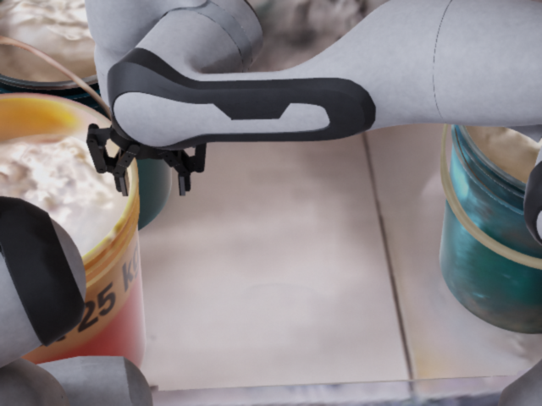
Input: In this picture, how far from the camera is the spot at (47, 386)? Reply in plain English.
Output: The spot at (47, 386) sits about 75 cm away.
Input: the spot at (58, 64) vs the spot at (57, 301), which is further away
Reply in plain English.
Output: That would be the spot at (58, 64).
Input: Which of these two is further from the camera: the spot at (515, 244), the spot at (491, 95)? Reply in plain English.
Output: The spot at (515, 244) is more distant.
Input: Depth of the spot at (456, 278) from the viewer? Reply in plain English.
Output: That's 147 cm.
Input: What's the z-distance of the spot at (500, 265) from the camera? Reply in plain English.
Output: 135 cm.
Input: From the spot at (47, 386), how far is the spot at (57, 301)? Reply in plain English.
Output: The distance is about 12 cm.
